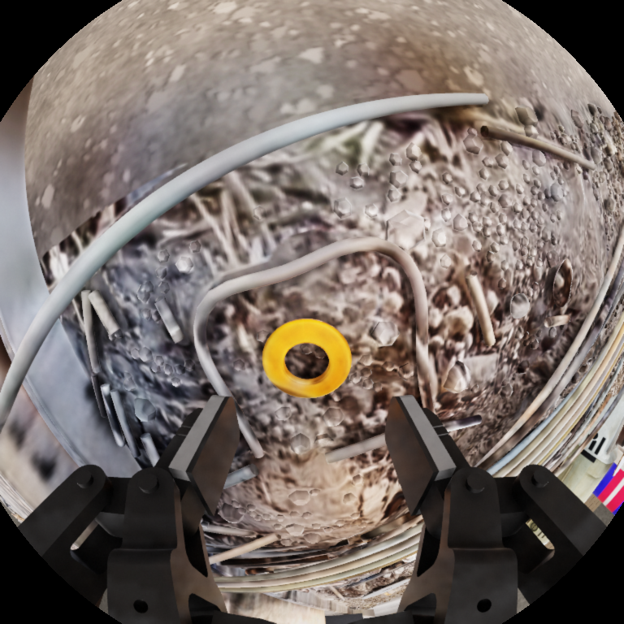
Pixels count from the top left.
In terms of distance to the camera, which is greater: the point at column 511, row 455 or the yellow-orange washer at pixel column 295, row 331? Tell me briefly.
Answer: The point at column 511, row 455 is further.
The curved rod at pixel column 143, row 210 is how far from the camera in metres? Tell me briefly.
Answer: Maybe 0.049m.
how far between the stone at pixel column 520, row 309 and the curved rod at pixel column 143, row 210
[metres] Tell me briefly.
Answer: The distance is about 0.169m.
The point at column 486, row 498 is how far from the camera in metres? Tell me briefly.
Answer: The point at column 486, row 498 sits about 0.034m away.
